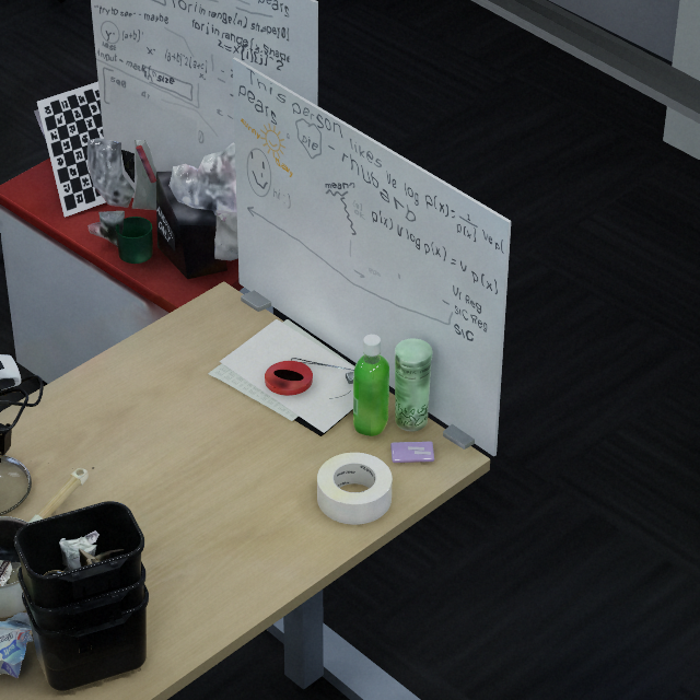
From the image, the width of the white tape roll at x=339, y=475 is estimated at 0.13 metres.
To grasp the red tape roll at x=294, y=384, the gripper must open about 0.09 metres.
The distance of the red tape roll at x=294, y=384 from the white tape roll at x=339, y=475 is about 0.28 metres.
